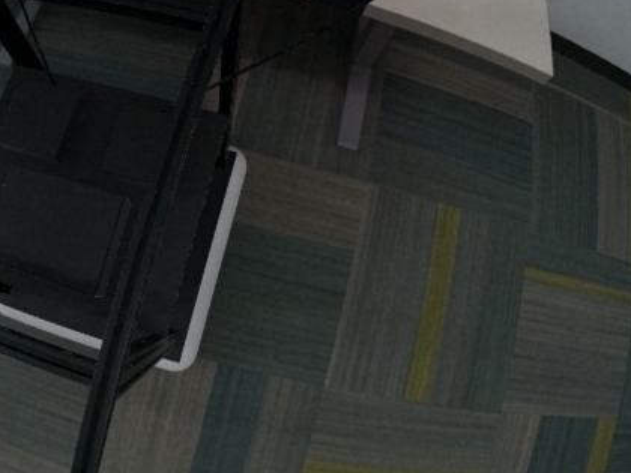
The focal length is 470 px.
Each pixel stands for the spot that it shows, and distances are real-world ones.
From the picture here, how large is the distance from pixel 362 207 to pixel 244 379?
0.600 m

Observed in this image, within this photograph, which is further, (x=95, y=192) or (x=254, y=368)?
(x=254, y=368)

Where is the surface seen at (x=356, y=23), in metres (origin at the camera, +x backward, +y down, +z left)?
(-1.498, -0.728, -0.158)

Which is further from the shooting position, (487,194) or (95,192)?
(487,194)

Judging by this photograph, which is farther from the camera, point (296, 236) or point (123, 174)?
point (296, 236)

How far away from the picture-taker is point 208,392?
1.207 meters

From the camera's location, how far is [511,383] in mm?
1411

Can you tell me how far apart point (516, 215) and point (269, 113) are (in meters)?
0.893

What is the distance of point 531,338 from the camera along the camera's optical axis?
1.452 metres

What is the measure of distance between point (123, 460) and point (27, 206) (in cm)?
85.1

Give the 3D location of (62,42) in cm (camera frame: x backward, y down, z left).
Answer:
(-126.8, -62.6, 81.1)

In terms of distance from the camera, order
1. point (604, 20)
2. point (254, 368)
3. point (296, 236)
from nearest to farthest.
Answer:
point (254, 368), point (296, 236), point (604, 20)

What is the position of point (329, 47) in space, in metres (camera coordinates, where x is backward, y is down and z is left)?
(-1.466, -0.623, -0.058)

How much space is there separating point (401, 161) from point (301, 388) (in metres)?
0.746

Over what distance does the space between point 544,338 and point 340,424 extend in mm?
757

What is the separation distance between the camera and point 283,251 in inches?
51.88

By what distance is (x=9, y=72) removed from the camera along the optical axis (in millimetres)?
1213

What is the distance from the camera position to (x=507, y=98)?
1596 millimetres

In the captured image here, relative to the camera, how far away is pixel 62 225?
613mm

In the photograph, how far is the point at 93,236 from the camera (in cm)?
62.1

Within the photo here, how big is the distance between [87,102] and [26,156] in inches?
5.63

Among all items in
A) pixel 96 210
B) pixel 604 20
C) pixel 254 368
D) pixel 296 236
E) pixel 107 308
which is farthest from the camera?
pixel 604 20

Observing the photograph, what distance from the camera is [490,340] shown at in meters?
1.417
